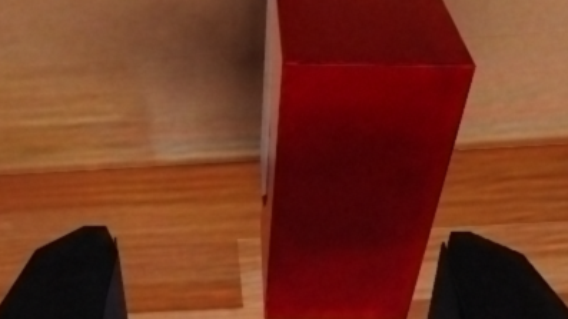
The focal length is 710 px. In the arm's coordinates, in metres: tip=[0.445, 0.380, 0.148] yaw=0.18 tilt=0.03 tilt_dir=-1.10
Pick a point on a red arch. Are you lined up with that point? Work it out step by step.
Red arch: pixel (372, 186)
Where the gripper would land: (260, 41)
Error right in the image ~ 0.017 m
Error up in the image ~ 0.002 m
Image right, in the arm's axes = (cos(yaw), sin(yaw)) = (cos(0.18), sin(0.18)) = (0.984, 0.179)
Image up, in the arm's axes = (-sin(yaw), cos(yaw)) = (-0.179, 0.984)
Move = error right * image right + error up * image up = 0.017 * (0.984, 0.179) + 0.002 * (-0.179, 0.984) = (0.016, 0.005) m
Target = tip + move = (0.445, 0.380) + (0.016, 0.005) = (0.461, 0.385) m
Length of the move = sqrt(0.016**2 + 0.005**2) = 0.017 m
Lined up (within 0.02 m)? 0.017 < 0.02, so yes
